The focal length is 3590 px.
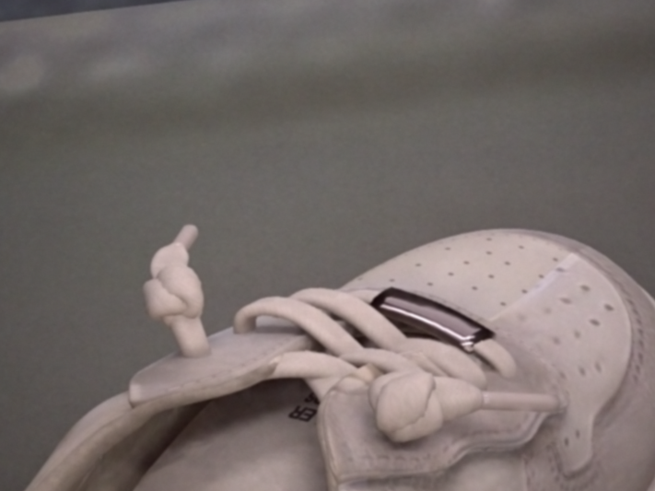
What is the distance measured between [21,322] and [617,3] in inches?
5.88

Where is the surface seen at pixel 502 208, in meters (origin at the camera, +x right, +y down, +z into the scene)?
(0.034, -0.007, 0.696)

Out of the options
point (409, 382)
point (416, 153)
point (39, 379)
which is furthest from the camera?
point (416, 153)

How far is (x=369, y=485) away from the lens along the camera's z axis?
0.53 meters

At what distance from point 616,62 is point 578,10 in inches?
0.63

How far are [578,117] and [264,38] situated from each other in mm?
67

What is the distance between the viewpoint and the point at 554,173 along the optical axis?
0.70 m

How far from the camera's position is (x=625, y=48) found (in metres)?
0.73

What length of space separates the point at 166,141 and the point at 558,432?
6.41 inches

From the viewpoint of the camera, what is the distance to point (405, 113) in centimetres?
71.8

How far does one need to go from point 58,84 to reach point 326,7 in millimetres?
58

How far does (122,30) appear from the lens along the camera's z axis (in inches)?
28.81

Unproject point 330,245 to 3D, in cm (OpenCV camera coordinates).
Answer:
(0.1, 0.0, 68.9)

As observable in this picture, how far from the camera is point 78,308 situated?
0.68m

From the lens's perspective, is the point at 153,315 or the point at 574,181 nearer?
the point at 153,315

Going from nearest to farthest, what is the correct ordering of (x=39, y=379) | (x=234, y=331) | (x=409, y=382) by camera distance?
(x=409, y=382) < (x=234, y=331) < (x=39, y=379)

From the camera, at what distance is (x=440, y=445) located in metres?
0.55

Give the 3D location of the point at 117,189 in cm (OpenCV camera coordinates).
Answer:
(-4.1, -1.1, 70.2)

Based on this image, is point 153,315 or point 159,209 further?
point 159,209

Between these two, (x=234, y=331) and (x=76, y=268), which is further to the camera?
(x=76, y=268)

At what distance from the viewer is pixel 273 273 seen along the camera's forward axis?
68.3 centimetres

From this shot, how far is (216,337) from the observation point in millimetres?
566
